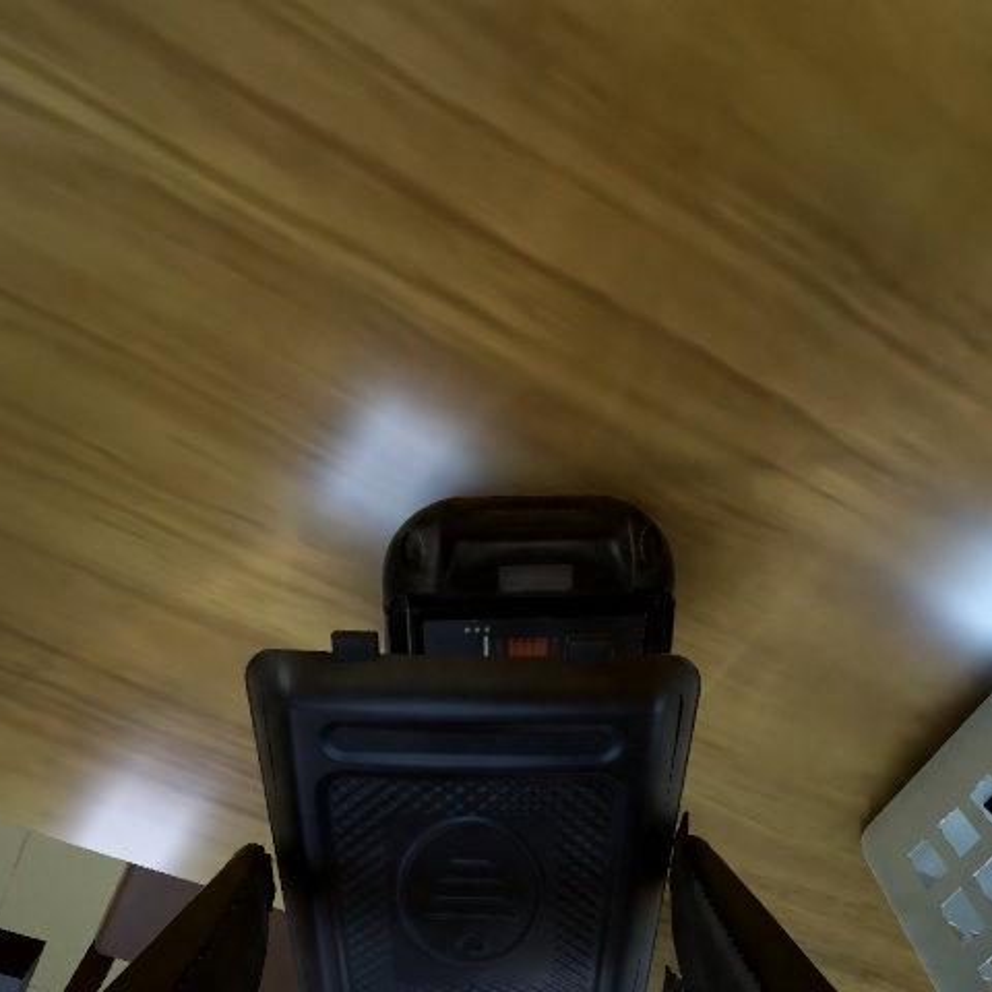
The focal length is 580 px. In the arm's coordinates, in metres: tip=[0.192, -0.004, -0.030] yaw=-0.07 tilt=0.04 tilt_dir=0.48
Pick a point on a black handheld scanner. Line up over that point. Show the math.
Black handheld scanner: at (437, 556)
Spot straight below the gripper: (472, 680)
Offset right in the image ≈ -0.007 m
Offset up in the image ≈ 0.033 m
Image right, in the arm's axes = (cos(yaw), sin(yaw)) = (cos(-0.07), sin(-0.07)) = (0.998, -0.070)
Image up, in the arm's axes = (-sin(yaw), cos(yaw)) = (0.070, 0.998)
Move = offset right · image right + offset up · image up = -0.007 · (0.998, -0.070) + 0.033 · (0.070, 0.998) = (-0.005, 0.033) m
Goal = tip + move = (0.192, -0.004) + (-0.005, 0.033) = (0.187, 0.029) m
Length of the move = √((-0.005)² + 0.033²) = 0.033 m
Lined up already (within 0.02 m)? 0.033 ≥ 0.02, so no
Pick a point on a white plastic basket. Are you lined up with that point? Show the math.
White plastic basket: at (964, 875)
Spot straight below the gripper: (472, 680)
Offset right in the image ≈ 0.126 m
Offset up in the image ≈ -0.055 m
Image right, in the arm's axes = (cos(yaw), sin(yaw)) = (cos(-0.07), sin(-0.07)) = (0.998, -0.070)
Image up, in the arm's axes = (-sin(yaw), cos(yaw)) = (0.070, 0.998)
Move = offset right · image right + offset up · image up = 0.126 · (0.998, -0.070) + (-0.055) · (0.070, 0.998) = (0.122, -0.064) m
Goal = tip + move = (0.192, -0.004) + (0.122, -0.064) = (0.314, -0.068) m
Length of the move = √(0.122² + (-0.064)²) = 0.138 m
Lined up (within 0.02 m)? 0.138 ≥ 0.02, so no
